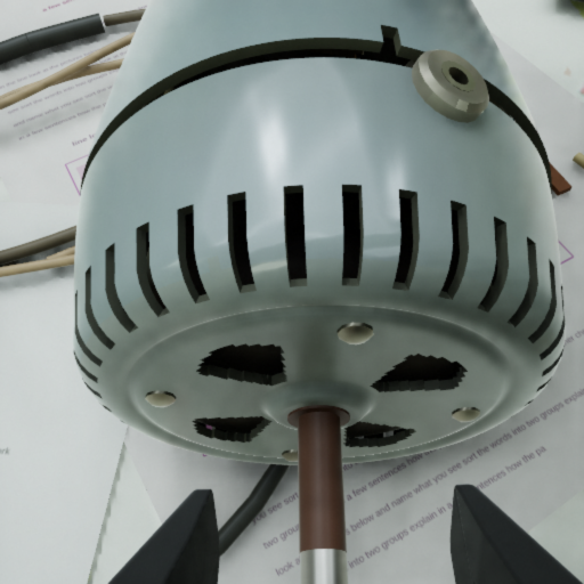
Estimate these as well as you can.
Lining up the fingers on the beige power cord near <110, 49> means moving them 3.1 inches to the left and 2.3 inches up.
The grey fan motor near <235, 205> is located 2.1 inches from the end effector's fingertips.
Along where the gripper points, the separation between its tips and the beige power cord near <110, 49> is 6.7 inches.
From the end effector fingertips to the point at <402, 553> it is 2.4 inches.
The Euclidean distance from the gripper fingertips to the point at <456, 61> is 3.0 inches.
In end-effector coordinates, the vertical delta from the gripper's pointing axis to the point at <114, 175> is 2.0 inches up.
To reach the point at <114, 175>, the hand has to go left.
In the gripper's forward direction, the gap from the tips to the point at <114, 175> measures 1.0 inches.
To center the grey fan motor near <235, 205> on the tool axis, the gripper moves 0.7 inches to the left and 1.8 inches up.
